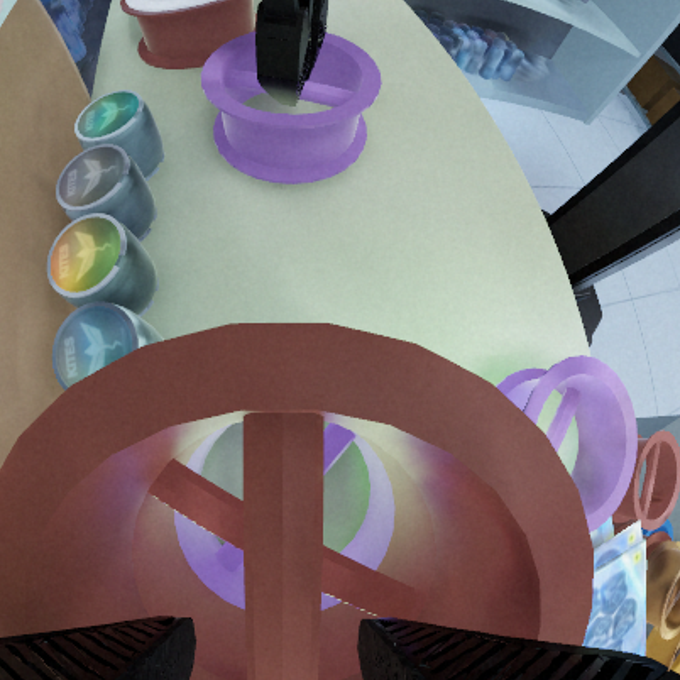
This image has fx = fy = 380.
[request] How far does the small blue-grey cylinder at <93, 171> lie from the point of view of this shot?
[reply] approximately 19.0 centimeters
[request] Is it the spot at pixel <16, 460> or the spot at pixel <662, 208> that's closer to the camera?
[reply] the spot at pixel <16, 460>
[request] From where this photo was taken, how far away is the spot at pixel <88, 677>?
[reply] approximately 2.4 centimeters
